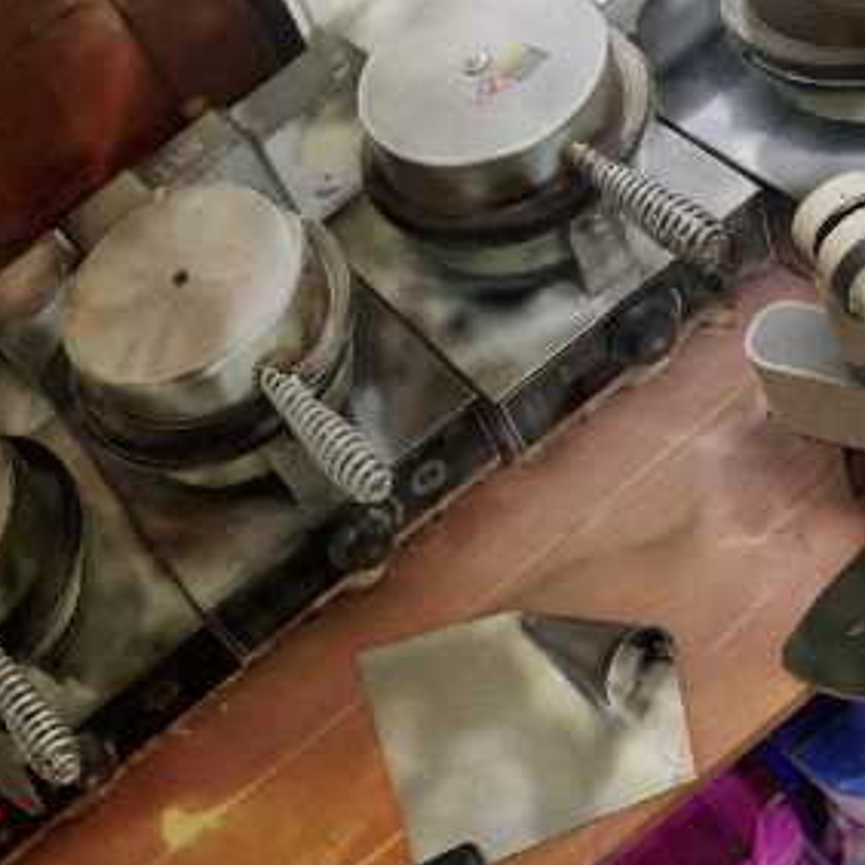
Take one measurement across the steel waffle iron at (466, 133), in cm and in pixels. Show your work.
Real size ≈ 34.3 cm
Opposite edges: (358, 9), (663, 358)
Apparent size = √((663 - 358)² + (358 - 9)²) = 463 px
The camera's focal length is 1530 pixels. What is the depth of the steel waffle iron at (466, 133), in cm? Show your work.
Distance = focal length × real size / apparent size = 1530 × 34.3 / 463 = 113.3 cm
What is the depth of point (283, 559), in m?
1.089
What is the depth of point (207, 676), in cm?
112.0
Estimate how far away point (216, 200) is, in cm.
107.2
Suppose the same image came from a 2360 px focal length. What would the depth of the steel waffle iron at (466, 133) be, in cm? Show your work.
Distance = focal length × real size / apparent size = 2360 × 34.3 / 463 = 174.8 cm
